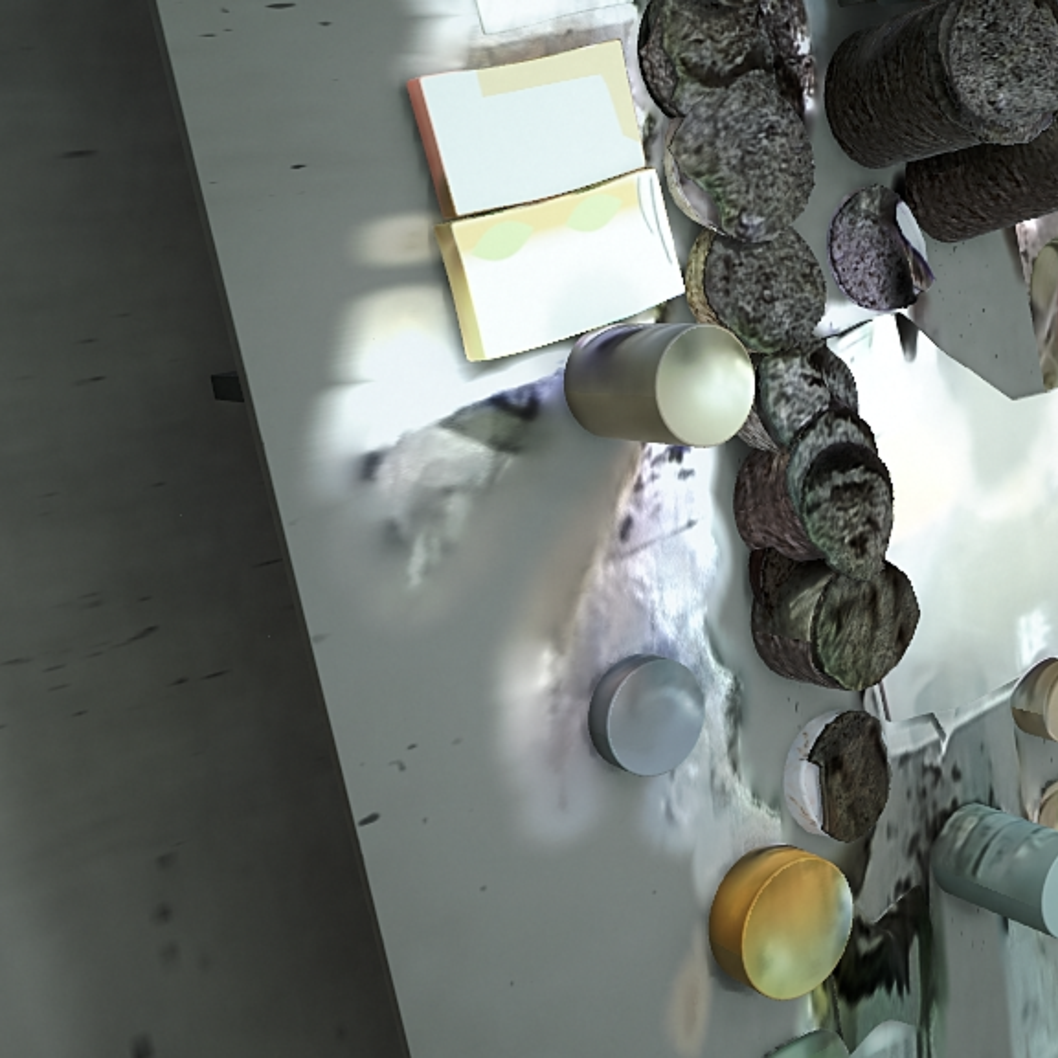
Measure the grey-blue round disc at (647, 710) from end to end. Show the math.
Real span ≈ 16.6 cm
Edges: (627, 771), (665, 657)
Span in the image = √((665 − 627)² + (771 − 657)²) = 120 px
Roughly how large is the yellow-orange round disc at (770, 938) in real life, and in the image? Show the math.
Real span ≈ 21.5 cm
Edges: (747, 986), (813, 854)
Span in the image = √((813 − 747)² + (986 − 854)²) = 148 px
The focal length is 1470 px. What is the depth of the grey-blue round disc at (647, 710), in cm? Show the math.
Depth = focal length × real span / span in the image = 1470 × 16.6 / 120 = 203.4 cm
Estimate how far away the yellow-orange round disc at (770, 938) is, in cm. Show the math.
Depth = focal length × real span / span in the image = 1470 × 21.5 / 148 = 213.5 cm
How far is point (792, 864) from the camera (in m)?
2.19
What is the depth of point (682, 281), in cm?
201.0
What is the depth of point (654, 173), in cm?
196.6
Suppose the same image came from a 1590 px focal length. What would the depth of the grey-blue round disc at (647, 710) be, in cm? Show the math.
Depth = focal length × real span / span in the image = 1590 × 16.6 / 120 = 220.0 cm
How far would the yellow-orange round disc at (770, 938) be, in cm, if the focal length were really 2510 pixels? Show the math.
Depth = focal length × real span / span in the image = 2510 × 21.5 / 148 = 364.6 cm
